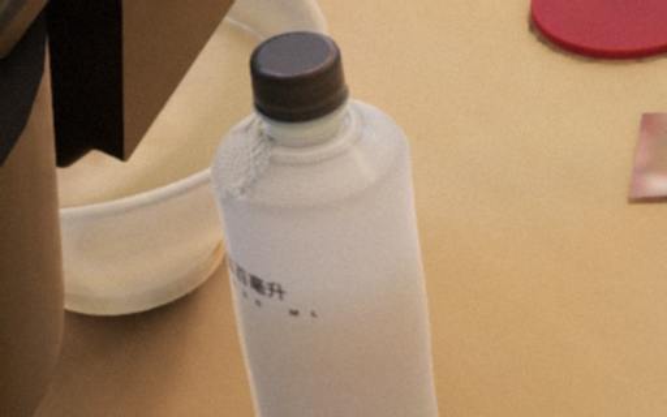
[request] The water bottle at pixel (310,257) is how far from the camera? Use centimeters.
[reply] about 58.8 centimetres
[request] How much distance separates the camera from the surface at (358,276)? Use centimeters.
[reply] about 59.7 centimetres
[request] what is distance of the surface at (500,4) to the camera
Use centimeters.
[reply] about 94.3 centimetres
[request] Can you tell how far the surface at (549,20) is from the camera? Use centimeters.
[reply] about 91.6 centimetres
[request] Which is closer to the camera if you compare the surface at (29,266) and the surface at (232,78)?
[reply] the surface at (29,266)
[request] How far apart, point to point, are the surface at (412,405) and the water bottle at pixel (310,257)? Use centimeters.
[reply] about 8.3 centimetres
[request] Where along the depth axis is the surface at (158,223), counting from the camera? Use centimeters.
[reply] about 70.7 centimetres
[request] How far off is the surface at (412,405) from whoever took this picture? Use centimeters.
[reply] about 64.3 centimetres
